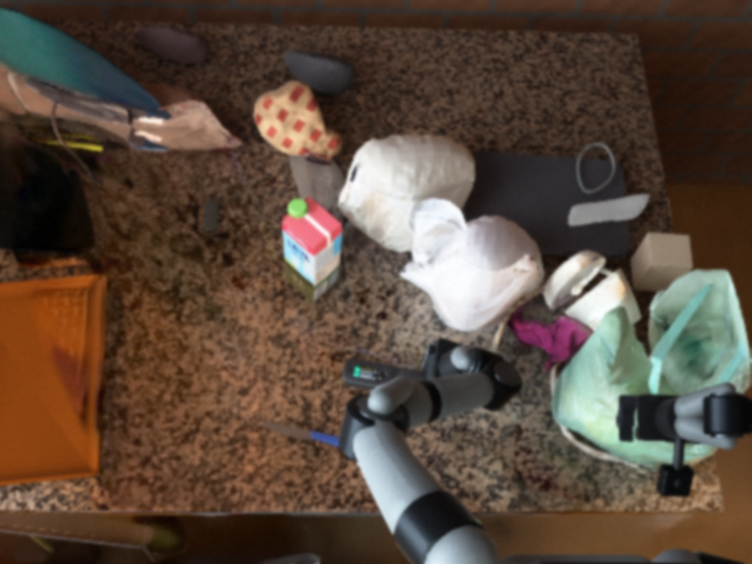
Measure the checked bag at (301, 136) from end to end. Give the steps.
Actual size ≈ 17.0 cm
Endpoints: (273, 91), (318, 163)
Size in the image = √((318 − 273)² + (163 − 91)²) = 85 px
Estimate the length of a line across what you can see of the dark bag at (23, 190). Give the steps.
Actual size ≈ 22.3 cm
Endpoints: (20, 250), (27, 139)
Size in the image = √((27 − 20)² + (250 − 139)²) = 111 px
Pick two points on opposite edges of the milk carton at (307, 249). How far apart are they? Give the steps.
Actual size ≈ 10.1 cm
Endpoints: (284, 249), (339, 249)
Size in the image = 339 − 284 = 55 px
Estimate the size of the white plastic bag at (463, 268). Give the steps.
Actual size ≈ 24.2 cm
Endpoints: (411, 252), (532, 290)
Size in the image = √((532 − 411)² + (290 − 252)²) = 127 px
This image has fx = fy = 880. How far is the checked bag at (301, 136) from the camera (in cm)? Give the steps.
Depth = focal length × actual size / size in the image = 880 × 17.0 / 85 = 176.0 cm
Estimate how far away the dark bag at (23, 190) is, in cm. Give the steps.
Depth = focal length × actual size / size in the image = 880 × 22.3 / 111 = 176.8 cm
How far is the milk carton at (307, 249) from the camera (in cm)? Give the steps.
Depth = focal length × actual size / size in the image = 880 × 10.1 / 55 = 161.6 cm
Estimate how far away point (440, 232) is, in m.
1.60
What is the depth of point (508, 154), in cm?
183.0
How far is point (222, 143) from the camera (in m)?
1.81
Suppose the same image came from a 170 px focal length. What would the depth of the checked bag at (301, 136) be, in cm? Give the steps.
Depth = focal length × actual size / size in the image = 170 × 17.0 / 85 = 34.0 cm
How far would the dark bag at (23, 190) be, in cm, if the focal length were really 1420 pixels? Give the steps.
Depth = focal length × actual size / size in the image = 1420 × 22.3 / 111 = 285.3 cm
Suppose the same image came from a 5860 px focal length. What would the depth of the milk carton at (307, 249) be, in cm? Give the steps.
Depth = focal length × actual size / size in the image = 5860 × 10.1 / 55 = 1076.1 cm
